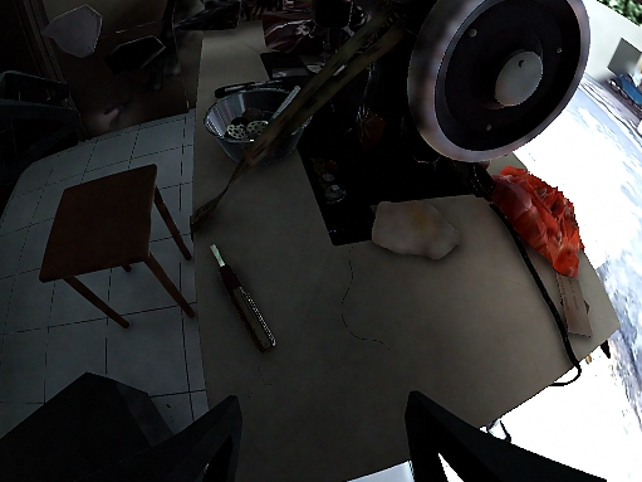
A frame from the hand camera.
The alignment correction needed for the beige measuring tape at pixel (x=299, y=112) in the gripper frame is 1.4 centimeters left and 11.6 centimeters up.
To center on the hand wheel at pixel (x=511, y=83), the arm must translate right.
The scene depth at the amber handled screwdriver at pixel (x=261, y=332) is 17.6 centimeters.
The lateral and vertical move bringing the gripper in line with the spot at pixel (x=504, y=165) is 22.8 centimeters right and 10.2 centimeters up.
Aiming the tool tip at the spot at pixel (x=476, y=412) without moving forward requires 10.6 centimeters right and 6.2 centimeters down.
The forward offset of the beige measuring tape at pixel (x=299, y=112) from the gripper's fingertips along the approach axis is 11.4 centimeters.
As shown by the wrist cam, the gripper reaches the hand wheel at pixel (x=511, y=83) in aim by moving up.
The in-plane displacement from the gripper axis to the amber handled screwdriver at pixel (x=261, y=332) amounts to 3.4 centimeters left and 1.2 centimeters down.
